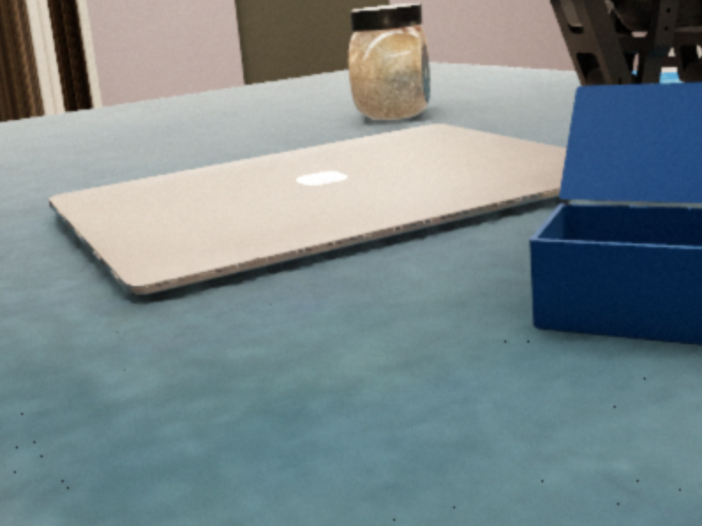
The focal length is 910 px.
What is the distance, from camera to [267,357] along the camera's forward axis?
33.0 cm

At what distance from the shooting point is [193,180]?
0.57 metres

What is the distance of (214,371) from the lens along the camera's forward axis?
0.32 metres

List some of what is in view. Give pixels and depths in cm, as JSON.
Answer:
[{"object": "silver laptop", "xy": [425, 165], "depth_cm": 56.1}, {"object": "jar", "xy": [376, 92], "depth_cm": 79.1}]

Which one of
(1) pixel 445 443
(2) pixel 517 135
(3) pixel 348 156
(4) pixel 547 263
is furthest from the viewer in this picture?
(2) pixel 517 135

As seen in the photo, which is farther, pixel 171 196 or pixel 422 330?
pixel 171 196

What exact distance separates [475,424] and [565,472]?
34mm

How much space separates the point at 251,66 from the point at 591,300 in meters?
1.59

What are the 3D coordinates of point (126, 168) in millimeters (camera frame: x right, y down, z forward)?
(-181, -76, 712)

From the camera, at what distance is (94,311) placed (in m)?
0.39

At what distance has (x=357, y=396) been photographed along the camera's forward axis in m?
0.29

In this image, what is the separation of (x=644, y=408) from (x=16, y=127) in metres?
0.91

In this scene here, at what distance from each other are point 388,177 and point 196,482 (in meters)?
0.31

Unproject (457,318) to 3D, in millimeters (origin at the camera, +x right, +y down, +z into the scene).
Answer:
(40, 21, 351)

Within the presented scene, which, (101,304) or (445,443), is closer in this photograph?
(445,443)

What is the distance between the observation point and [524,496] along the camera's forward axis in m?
0.23

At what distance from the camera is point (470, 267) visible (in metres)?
0.41

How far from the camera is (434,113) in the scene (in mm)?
831
